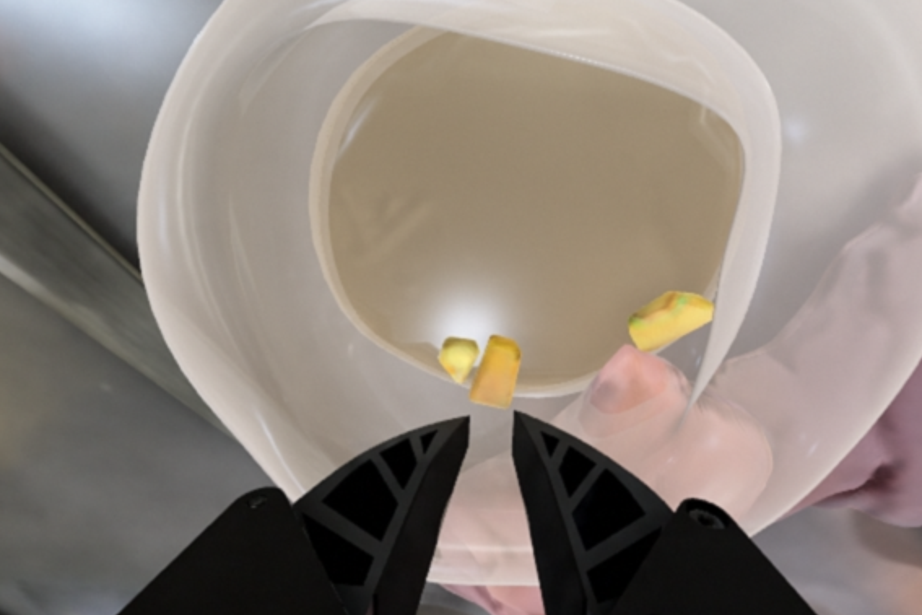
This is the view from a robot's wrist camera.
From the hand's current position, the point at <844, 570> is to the right.
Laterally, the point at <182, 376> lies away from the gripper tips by 12.2 cm to the left.
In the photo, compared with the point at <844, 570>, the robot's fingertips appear higher.
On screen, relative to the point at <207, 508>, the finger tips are higher.
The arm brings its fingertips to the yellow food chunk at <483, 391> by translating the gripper 0.3 cm to the left, 0.7 cm up and 1.7 cm forward.
